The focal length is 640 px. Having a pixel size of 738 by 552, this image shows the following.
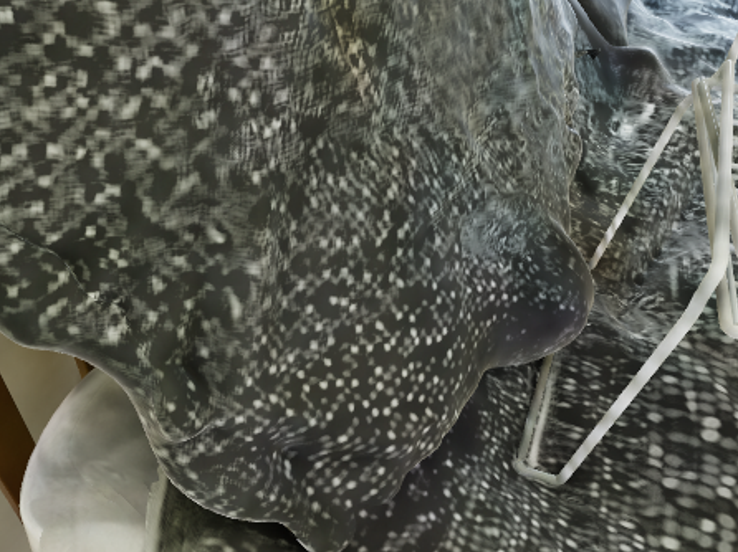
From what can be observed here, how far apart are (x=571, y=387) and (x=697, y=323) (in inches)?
4.60

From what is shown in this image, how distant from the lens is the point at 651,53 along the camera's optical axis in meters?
0.75

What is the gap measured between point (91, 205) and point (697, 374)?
1.328ft

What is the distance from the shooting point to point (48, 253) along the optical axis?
0.24 meters

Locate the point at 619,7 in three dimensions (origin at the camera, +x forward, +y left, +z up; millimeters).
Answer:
(794, -281, 301)

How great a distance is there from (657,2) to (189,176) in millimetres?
909

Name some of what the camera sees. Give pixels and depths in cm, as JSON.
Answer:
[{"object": "dark patterned pillow", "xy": [295, 35], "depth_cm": 28.4}, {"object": "white wire rack", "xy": [725, 314], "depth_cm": 28.7}]

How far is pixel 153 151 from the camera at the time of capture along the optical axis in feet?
0.84

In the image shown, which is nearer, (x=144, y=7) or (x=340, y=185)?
(x=144, y=7)

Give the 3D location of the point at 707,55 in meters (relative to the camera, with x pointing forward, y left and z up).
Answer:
(0.799, -0.382, 0.247)

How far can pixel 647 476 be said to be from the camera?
1.328ft

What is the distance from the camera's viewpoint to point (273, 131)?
0.924 feet

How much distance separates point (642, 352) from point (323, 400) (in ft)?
0.93

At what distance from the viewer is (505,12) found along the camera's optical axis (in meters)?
0.50

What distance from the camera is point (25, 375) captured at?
0.63 meters

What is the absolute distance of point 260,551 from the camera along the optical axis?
0.33m
